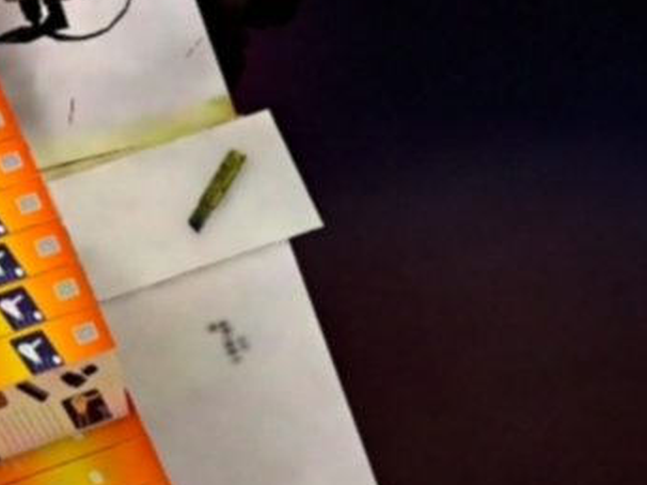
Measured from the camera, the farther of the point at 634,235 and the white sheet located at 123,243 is the point at 634,235.
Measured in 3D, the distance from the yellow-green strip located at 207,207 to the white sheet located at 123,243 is 0.10 metres.
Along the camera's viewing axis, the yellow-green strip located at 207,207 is 4.51 metres out.
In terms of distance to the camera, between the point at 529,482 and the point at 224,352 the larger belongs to the point at 529,482.
